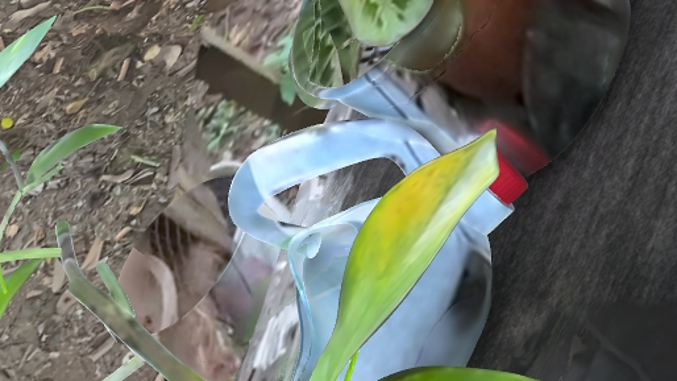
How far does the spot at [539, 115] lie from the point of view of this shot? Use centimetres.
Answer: 68.8 cm
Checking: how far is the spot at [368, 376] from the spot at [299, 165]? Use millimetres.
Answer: 113 mm
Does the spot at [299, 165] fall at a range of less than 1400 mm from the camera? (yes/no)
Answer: Yes
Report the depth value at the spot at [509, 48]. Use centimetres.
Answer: 66.7 cm
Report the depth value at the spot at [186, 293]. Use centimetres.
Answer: 211.2 cm
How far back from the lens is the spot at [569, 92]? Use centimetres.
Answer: 69.1 cm
